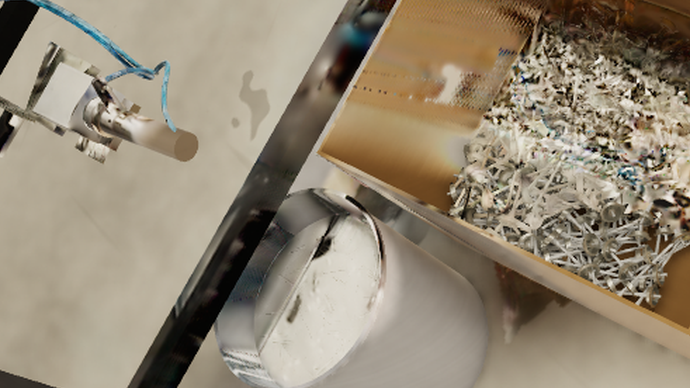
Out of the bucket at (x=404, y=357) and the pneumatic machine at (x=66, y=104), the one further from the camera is the bucket.
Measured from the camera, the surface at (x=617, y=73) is 5.4 ft away.
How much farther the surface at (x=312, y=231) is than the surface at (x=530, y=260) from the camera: 1.1 ft.
